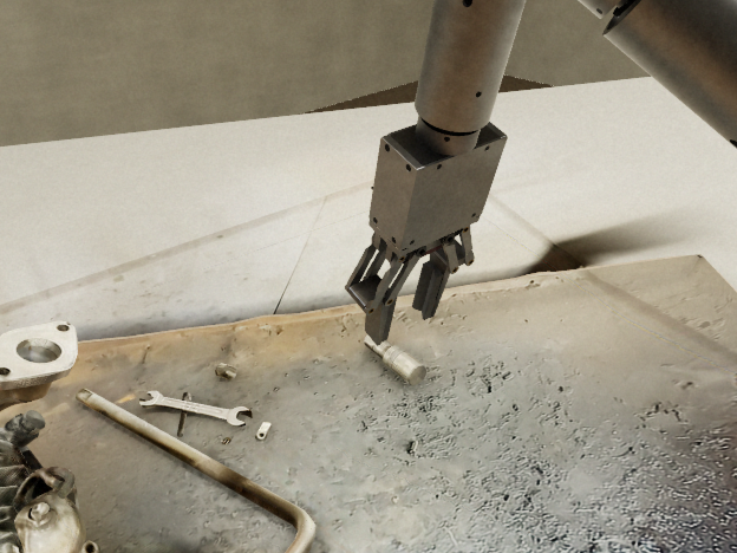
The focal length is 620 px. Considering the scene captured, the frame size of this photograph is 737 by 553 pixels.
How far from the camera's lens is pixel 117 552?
460 mm

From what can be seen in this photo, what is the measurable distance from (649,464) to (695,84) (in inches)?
11.72

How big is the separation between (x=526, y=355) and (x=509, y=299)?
9.1cm

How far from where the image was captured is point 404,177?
1.323ft

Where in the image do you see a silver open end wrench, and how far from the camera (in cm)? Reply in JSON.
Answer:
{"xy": [177, 405], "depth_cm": 57.7}

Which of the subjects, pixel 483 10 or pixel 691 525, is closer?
pixel 483 10

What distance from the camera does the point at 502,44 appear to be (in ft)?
1.132

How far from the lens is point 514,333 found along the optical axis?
2.082 ft

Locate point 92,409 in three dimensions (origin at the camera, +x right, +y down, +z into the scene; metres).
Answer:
(-0.262, 0.127, 0.590)

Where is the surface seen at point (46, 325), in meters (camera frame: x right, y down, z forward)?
(-0.222, 0.034, 0.429)

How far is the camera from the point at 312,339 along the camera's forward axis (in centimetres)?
65.7

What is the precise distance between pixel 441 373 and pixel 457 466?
11.3 centimetres

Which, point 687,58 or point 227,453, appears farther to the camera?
point 227,453

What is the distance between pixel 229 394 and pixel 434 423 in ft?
0.658

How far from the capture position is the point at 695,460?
480mm

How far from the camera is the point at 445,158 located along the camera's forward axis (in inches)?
15.73

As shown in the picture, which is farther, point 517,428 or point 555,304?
point 555,304

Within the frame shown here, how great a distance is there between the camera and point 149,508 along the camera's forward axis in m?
0.491
